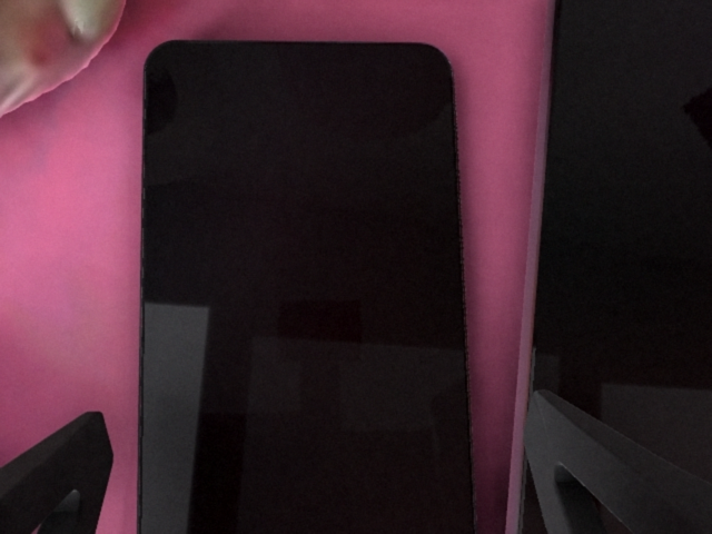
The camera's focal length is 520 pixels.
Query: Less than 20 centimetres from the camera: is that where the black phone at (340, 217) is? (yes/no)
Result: yes
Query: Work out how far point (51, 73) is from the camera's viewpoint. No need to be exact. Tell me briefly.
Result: 11 centimetres or so.
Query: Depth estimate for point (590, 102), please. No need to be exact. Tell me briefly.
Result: It's roughly 14 centimetres from the lens.
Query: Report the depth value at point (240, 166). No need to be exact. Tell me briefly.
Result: The camera is 13 centimetres from point (240, 166).
